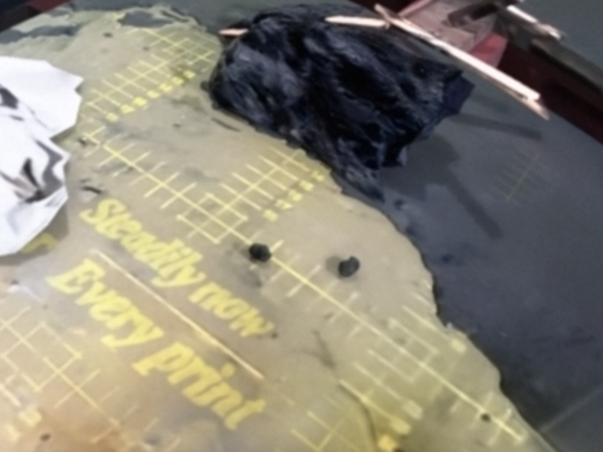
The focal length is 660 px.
Comparing how far the point at (536, 412) and the point at (447, 215) are from the camera, the farther is the point at (447, 215).
Comparing the point at (479, 332) with the point at (234, 85), the nearer to the camera is the point at (479, 332).
The distance between the camera and the point at (452, 296) comes out to 29 centimeters.
